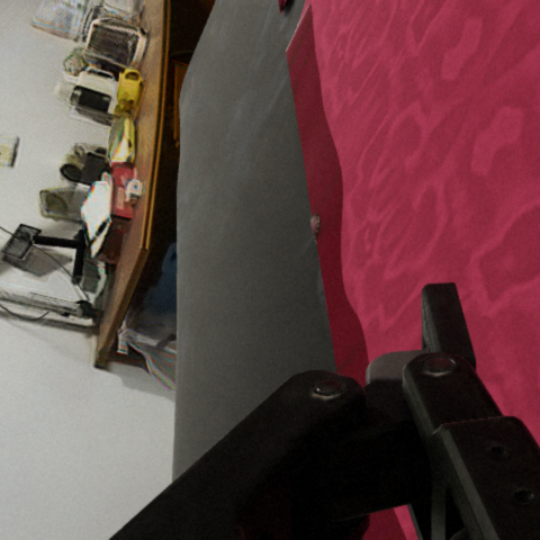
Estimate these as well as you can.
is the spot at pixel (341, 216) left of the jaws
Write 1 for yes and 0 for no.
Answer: 1
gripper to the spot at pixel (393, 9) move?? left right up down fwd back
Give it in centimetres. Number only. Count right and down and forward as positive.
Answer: -2.1, -4.9, 33.0
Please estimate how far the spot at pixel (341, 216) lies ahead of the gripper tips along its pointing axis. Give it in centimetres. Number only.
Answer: 29.7
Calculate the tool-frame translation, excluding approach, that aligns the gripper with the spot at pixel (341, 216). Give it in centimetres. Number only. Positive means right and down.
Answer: -5.1, 7.0
